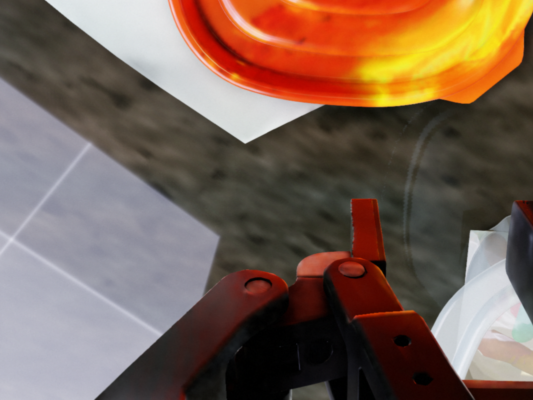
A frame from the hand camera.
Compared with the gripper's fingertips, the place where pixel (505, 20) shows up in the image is higher.
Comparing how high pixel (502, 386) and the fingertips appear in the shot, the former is lower.
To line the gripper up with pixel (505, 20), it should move 0.041 m to the right and 0.041 m up.
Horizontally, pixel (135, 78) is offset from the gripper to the left.
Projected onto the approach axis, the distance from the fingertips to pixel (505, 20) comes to 0.115 m.
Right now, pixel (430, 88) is 0.112 m from the gripper tips.
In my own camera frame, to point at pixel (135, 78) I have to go up.
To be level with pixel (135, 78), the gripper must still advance 0.123 m.
